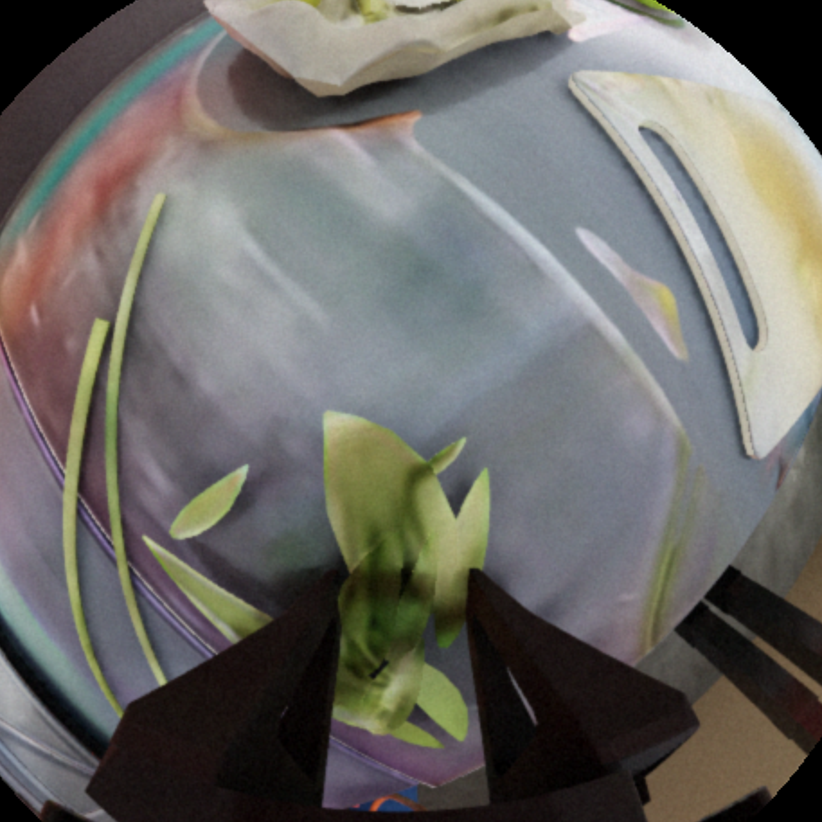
How far in the gripper's pointing direction does the green vegetable stalk at (x=112, y=504) lie beyond the fingertips in cm?
-> 1.7 cm
How far in the gripper's pointing direction does the long green vegetable stalk at (x=69, y=495) lie beyond the fingertips in cm?
-> 1.6 cm
How far in the gripper's pointing direction does the cutting board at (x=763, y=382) lie beyond the fingertips?
Options: 2.6 cm | 3.8 cm
-> 2.6 cm
If I wanted my jaws lined up with the long green vegetable stalk at (x=69, y=495), how far would I slide sideways?
Options: right by 15.4 cm | left by 15.4 cm
-> left by 15.4 cm
For alignment with the cutting board, how should the TCP move sideways and vertically in the tool frame?
Options: left by 17.4 cm, then up by 6.9 cm | right by 17.4 cm, then up by 6.9 cm | right by 17.4 cm, then down by 6.9 cm | left by 17.4 cm, then down by 6.9 cm
-> right by 17.4 cm, then up by 6.9 cm
From the jaws, how far left or right is the green vegetable stalk at (x=112, y=504)?
Options: right by 12.3 cm | left by 12.3 cm
-> left by 12.3 cm
How far vertically does the long green vegetable stalk at (x=69, y=495) sit from the gripper's forward line, in the gripper's own frame in cm?
-> up by 1.5 cm
